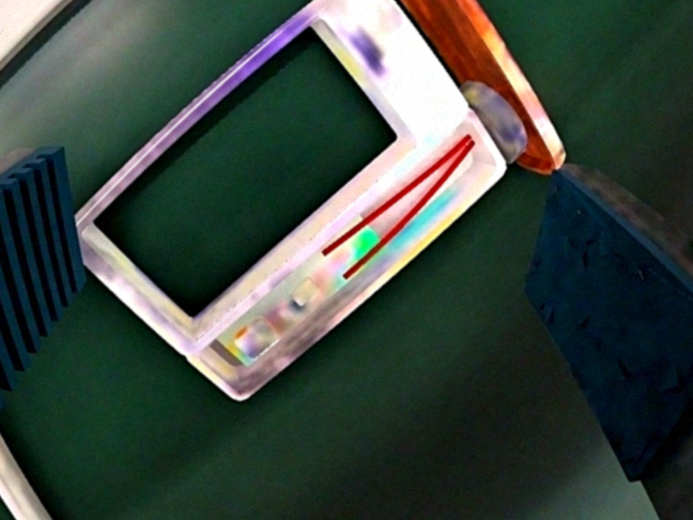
Question: Estimate how far from the lens the thick ring at column 512, row 136 is.
[a] 237 mm
[b] 108 mm
Answer: b

Question: Tell me the distance between the surface at column 605, row 442 and the thick ring at column 512, row 136.
[a] 337 mm
[b] 162 mm
[c] 701 mm
[d] 78 mm
Answer: b

Question: depth from camera for the surface at column 585, row 485
[a] 137 mm
[b] 203 mm
Answer: b

Question: Looking at this photo, what's the depth of the surface at column 64, row 164?
[a] 268 mm
[b] 134 mm
[c] 33 mm
[d] 67 mm
Answer: d

Question: 300 mm: is the surface at column 250, row 449 farther than that from the camera?
[a] No
[b] Yes
Answer: a

